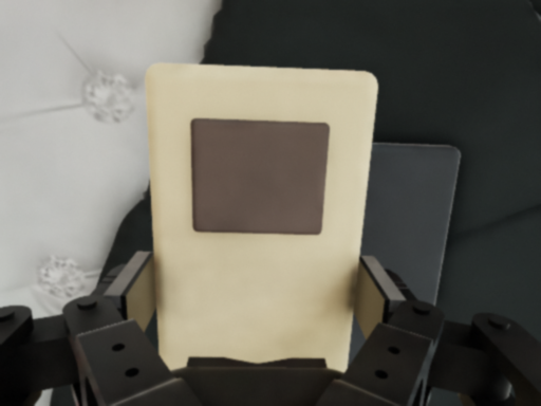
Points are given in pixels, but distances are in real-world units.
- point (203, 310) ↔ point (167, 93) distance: 7.9 cm
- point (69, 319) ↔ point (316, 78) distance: 9.8 cm
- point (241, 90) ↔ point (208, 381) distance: 8.5 cm
